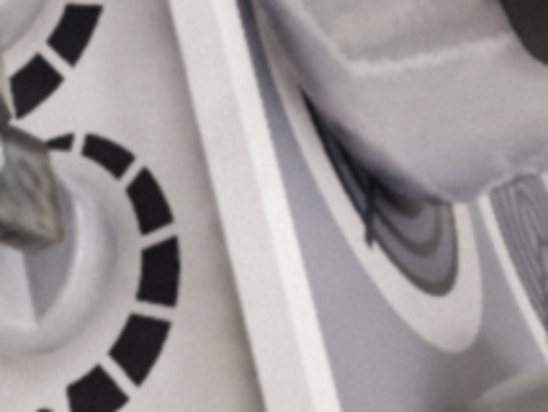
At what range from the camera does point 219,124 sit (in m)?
0.24

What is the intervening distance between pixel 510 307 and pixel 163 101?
135 mm

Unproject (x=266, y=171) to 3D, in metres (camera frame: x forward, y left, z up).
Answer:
(0.242, 0.001, 0.006)

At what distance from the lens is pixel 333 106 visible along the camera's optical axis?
268 millimetres

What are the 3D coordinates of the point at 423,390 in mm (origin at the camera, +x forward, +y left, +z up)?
(273, -30, -37)

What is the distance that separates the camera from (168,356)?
25.4 centimetres

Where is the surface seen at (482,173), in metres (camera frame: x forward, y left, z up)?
(0.283, -0.042, 0.006)

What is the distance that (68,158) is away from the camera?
277 mm

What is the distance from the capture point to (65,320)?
257 millimetres

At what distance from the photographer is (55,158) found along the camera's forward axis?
279mm

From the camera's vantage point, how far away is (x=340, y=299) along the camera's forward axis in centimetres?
25.0

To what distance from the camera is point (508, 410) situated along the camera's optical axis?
0.846 feet

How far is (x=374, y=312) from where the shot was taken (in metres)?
0.26

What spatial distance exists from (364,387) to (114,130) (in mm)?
74
